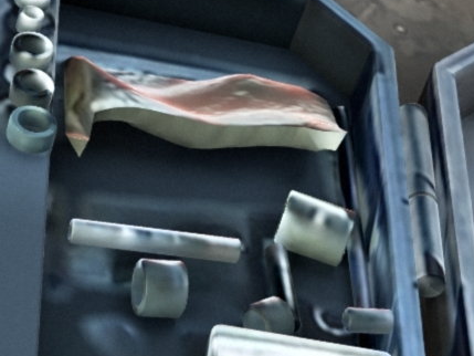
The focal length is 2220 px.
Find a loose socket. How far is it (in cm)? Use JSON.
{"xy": [155, 290], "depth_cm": 91.8}
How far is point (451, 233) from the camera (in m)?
0.992
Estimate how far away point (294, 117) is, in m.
1.014
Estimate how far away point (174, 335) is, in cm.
93.2
